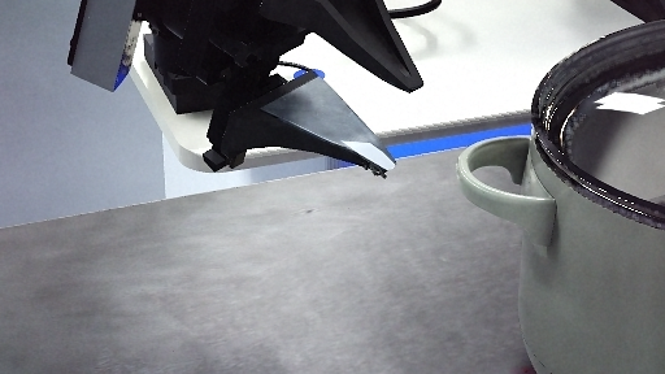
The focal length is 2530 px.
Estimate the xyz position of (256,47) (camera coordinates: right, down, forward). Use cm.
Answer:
(-3.6, -6.5, 118.4)

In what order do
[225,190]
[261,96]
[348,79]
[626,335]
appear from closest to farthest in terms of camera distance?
[626,335]
[261,96]
[225,190]
[348,79]

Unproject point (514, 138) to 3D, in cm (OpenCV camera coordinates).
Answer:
(8.5, -2.3, 117.5)

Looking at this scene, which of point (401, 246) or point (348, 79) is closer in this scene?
point (401, 246)

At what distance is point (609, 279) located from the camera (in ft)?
3.59

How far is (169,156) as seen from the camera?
2.12 metres

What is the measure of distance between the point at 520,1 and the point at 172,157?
1.848ft

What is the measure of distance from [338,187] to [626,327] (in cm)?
34.1

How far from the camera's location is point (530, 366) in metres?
1.23

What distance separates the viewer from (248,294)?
4.256ft

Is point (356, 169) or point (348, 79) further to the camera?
point (348, 79)

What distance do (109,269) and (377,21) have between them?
0.23 metres

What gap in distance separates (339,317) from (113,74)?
19.1 cm

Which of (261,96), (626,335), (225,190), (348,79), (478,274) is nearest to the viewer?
(626,335)

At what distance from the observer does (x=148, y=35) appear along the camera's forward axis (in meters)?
1.55

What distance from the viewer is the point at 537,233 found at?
112.5cm

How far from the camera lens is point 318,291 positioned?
129.8 cm

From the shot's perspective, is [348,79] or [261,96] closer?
[261,96]

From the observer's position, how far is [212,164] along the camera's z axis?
124.7 cm

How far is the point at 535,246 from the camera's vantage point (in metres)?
1.15

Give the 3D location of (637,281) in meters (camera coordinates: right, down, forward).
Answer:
(0.130, 0.040, 1.082)

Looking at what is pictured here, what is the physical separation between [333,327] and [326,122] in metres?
0.12

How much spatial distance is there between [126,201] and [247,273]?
1776mm
